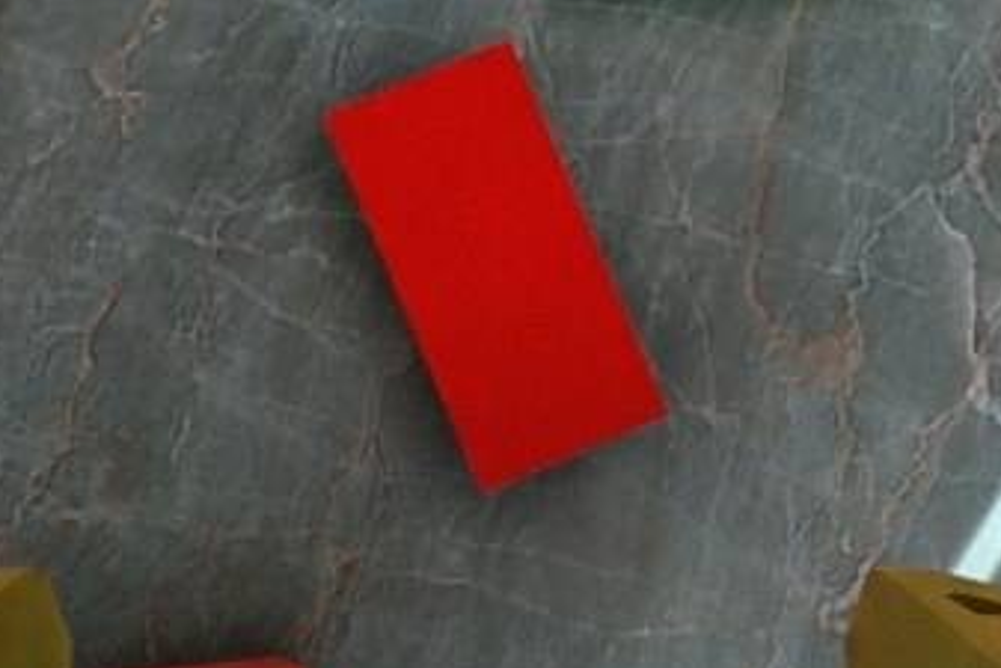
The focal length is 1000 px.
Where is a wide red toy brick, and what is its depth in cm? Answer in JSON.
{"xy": [488, 155], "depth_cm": 15.5}
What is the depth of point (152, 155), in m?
0.18
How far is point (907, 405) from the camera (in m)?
0.18
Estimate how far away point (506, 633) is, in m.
0.18
